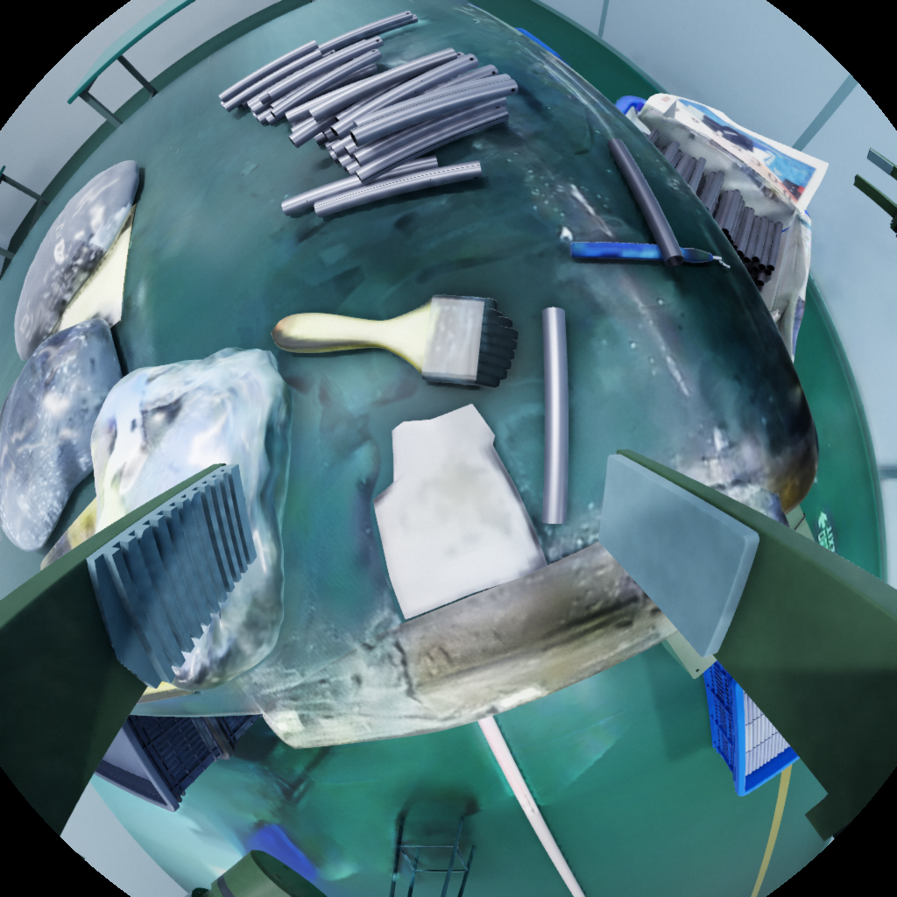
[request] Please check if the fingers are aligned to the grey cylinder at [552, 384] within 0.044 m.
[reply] No.
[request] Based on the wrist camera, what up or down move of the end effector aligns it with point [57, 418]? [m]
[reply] Up 0.007 m.
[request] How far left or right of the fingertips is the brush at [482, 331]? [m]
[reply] Right 0.041 m.
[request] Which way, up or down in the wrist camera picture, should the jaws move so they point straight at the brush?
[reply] Up.
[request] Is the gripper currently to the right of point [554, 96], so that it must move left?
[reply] No.
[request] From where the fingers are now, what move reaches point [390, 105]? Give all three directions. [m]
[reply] Left 0.026 m, up 0.245 m, forward 0.193 m.
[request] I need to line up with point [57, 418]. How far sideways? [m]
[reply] Left 0.364 m.
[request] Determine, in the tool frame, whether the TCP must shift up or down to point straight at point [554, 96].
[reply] Up.
